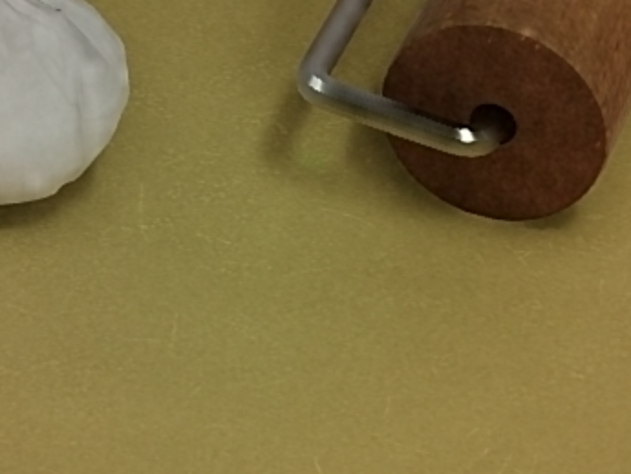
(1) What's the distance to the point at <577, 108> from the camera position? I need it in cm.
Solution: ~48 centimetres.
(2) Is the wooden double-ended rolling pin at pixel <522, 103> more distant from the camera than 100 centimetres?
Solution: No.
(3) 60 centimetres — is the point at <461, 46> closer than that to the camera?
Solution: Yes.
